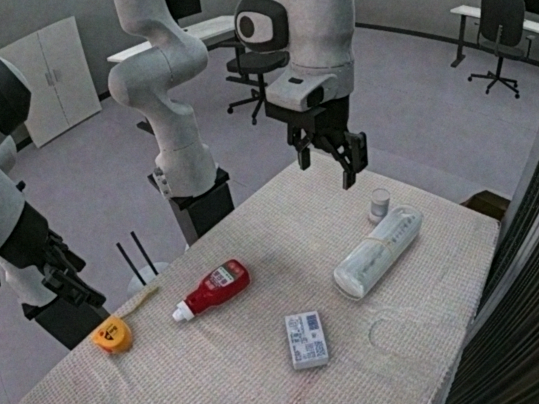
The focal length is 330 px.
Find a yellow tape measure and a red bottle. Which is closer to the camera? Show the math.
Yellow tape measure: pixel (107, 339), depth ≈ 48.1 cm
Red bottle: pixel (218, 290), depth ≈ 57.1 cm
Compare the depths: 48.1 < 57.1
Closer: yellow tape measure
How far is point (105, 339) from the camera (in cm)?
47.9
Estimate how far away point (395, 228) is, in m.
0.642
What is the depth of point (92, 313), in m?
0.661
